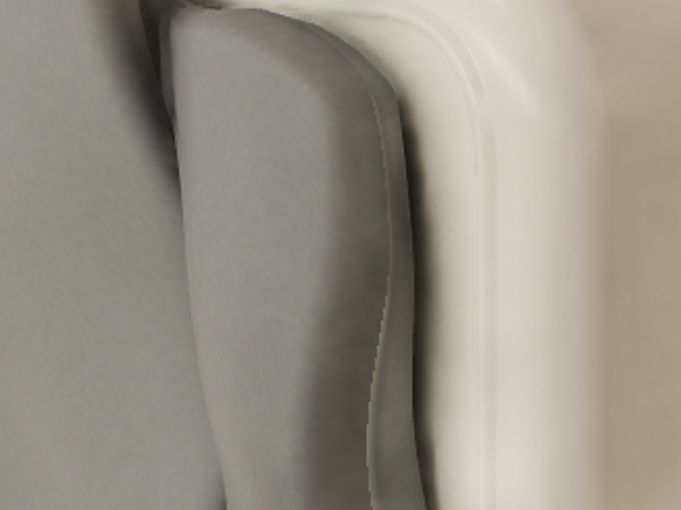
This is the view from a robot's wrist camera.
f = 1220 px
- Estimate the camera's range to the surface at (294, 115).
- From the look of it, the surface at (294, 115) is 18 cm from the camera.
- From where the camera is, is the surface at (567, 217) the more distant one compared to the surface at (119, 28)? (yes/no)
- No.
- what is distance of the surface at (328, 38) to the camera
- The surface at (328, 38) lies at roughly 18 cm from the camera.
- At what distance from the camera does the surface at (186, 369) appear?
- The distance from the camera to the surface at (186, 369) comes out to 22 cm.
